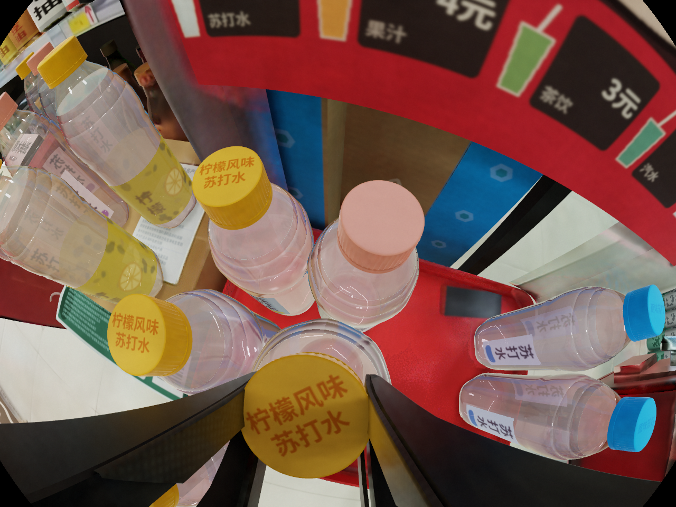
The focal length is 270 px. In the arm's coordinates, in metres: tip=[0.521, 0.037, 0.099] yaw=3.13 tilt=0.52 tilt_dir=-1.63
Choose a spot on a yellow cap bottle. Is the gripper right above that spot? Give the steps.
Yellow cap bottle: pixel (100, 125)
Spot straight below the gripper: (315, 386)
Error right in the picture: about -0.137 m
Error up in the picture: about 0.123 m
Picture right, in the arm's axes = (cos(yaw), sin(yaw)) = (cos(3.13), sin(3.13)) = (-1.000, 0.012)
Picture up, in the arm's axes = (-sin(yaw), cos(yaw)) = (-0.012, -1.000)
Move = error right * picture right + error up * picture up = -0.137 * (-1.000, 0.012) + 0.123 * (-0.012, -1.000) = (0.136, -0.125) m
Target = tip + move = (0.521, 0.037) + (0.136, -0.125) = (0.657, -0.088) m
Length of the move = sqrt(0.136^2 + (-0.125)^2) = 0.185 m
Lined up (within 0.02 m)? 0.185 >= 0.02, so no
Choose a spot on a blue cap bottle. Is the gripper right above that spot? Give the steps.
Blue cap bottle: pixel (600, 332)
Spot straight below the gripper: (315, 386)
Error right in the picture: about 0.166 m
Error up in the picture: about 0.006 m
Picture right, in the arm's axes = (cos(yaw), sin(yaw)) = (cos(3.13), sin(3.13)) = (-1.000, 0.012)
Picture up, in the arm's axes = (-sin(yaw), cos(yaw)) = (-0.012, -1.000)
Move = error right * picture right + error up * picture up = 0.166 * (-1.000, 0.012) + 0.006 * (-0.012, -1.000) = (-0.166, -0.004) m
Target = tip + move = (0.521, 0.037) + (-0.166, -0.004) = (0.355, 0.033) m
Length of the move = sqrt((-0.166)^2 + (-0.004)^2) = 0.166 m
Lined up (within 0.02 m)? 0.166 >= 0.02, so no
